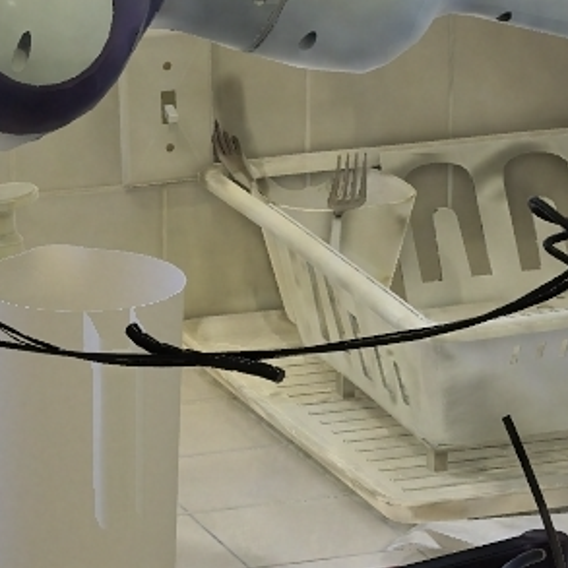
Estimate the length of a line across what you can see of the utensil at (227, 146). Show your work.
True size ≈ 5.5 cm
Opposite edges: (215, 121), (247, 188)
Apparent size = √((247 − 215)² + (188 − 121)²) = 74 px
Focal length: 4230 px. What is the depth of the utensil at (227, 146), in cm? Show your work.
Distance = focal length × true size ÷ apparent size = 4230 × 5.5 ÷ 74 = 314.4 cm
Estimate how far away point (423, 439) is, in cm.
276.6
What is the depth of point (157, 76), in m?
3.006
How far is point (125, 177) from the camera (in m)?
3.021
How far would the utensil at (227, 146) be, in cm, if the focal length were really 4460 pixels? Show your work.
Distance = focal length × true size ÷ apparent size = 4460 × 5.5 ÷ 74 = 331.5 cm
